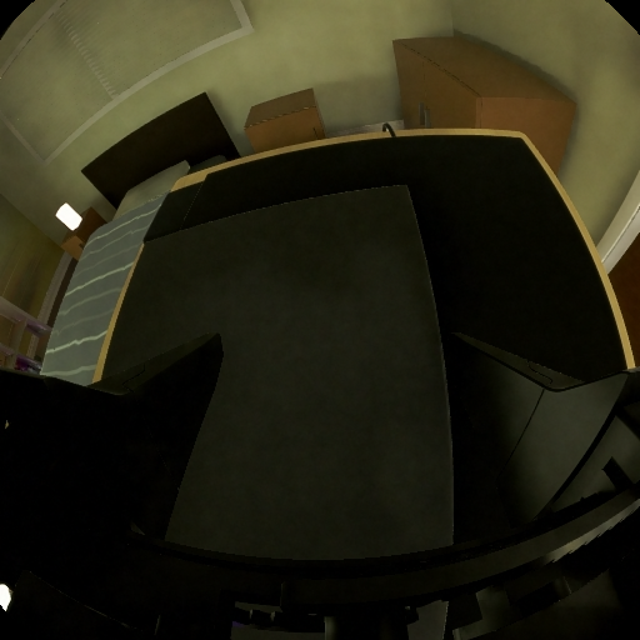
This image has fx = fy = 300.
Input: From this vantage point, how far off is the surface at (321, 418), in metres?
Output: 0.127 m
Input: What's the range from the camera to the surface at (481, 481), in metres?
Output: 0.113 m
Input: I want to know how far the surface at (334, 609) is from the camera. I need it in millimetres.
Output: 21 mm
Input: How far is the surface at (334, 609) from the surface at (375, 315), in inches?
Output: 5.1 in
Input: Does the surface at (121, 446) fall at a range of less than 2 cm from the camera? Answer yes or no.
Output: No
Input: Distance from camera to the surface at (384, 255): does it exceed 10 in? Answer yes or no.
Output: No
